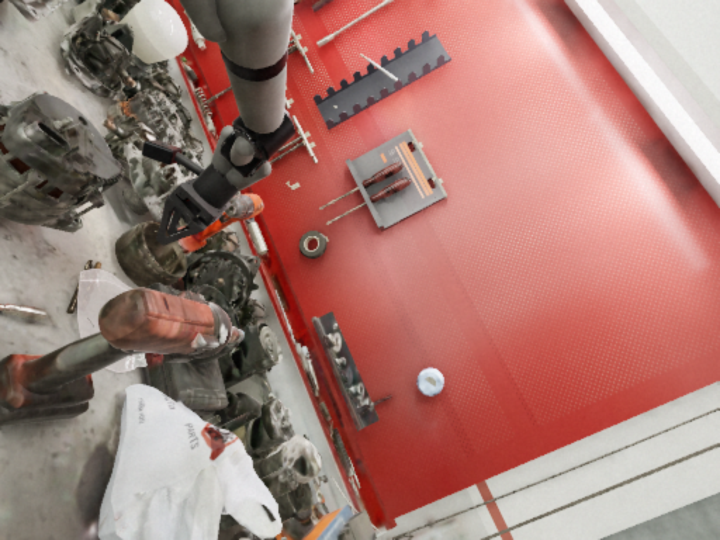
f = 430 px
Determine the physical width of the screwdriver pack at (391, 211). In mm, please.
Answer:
Around 168 millimeters.
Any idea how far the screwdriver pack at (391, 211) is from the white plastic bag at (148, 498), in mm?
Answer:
Around 692 millimeters.
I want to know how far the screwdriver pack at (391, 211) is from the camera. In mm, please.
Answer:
Around 969 millimeters.
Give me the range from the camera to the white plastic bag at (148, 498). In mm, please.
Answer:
Around 487 millimeters.
